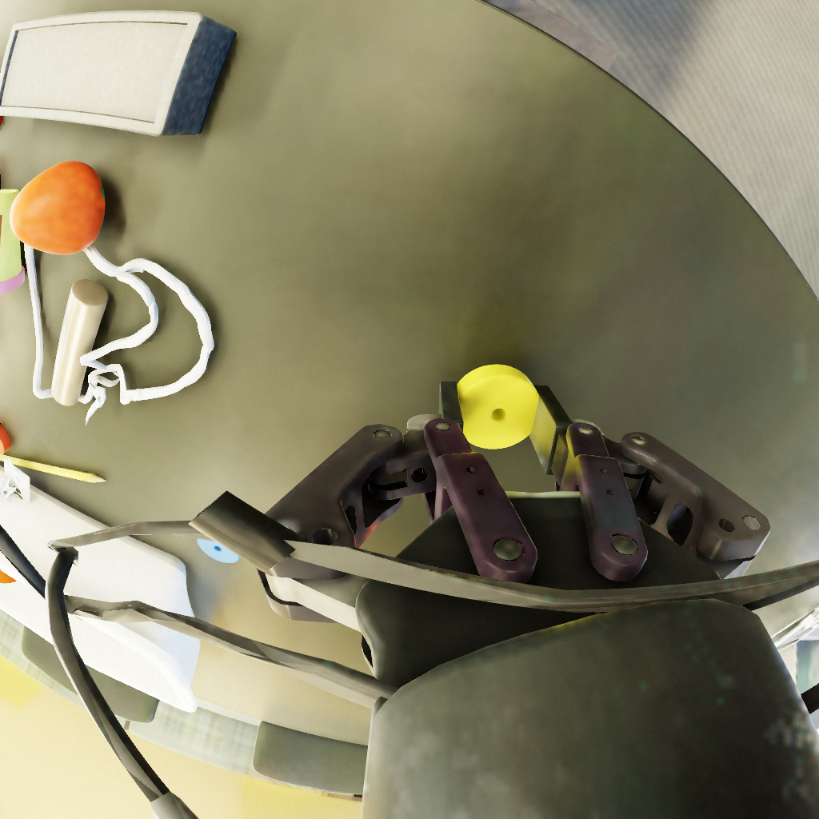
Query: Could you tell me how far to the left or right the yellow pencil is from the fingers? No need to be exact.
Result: 0.41 m left
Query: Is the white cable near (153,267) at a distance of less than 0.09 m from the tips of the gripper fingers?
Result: No
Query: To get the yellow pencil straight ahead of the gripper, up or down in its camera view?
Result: Down
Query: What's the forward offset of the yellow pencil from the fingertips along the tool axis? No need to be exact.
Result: 0.04 m
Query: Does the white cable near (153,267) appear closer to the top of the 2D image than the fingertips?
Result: Yes
